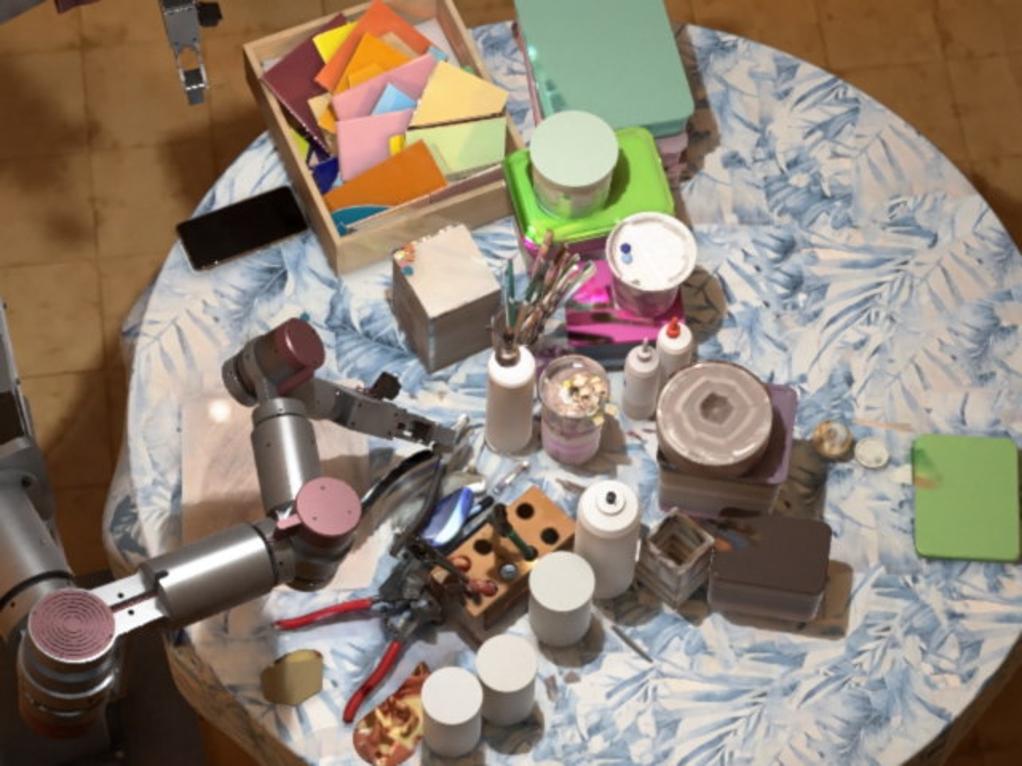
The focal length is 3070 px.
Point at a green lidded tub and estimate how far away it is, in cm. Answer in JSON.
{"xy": [580, 182], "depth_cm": 375.8}
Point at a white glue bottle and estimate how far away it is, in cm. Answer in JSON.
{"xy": [516, 382], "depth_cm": 371.9}
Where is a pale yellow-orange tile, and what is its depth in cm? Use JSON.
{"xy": [446, 102], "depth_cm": 396.9}
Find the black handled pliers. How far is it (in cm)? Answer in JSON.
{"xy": [408, 465], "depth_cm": 378.2}
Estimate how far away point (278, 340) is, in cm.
346.8
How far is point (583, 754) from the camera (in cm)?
370.2
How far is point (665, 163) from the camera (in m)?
4.005
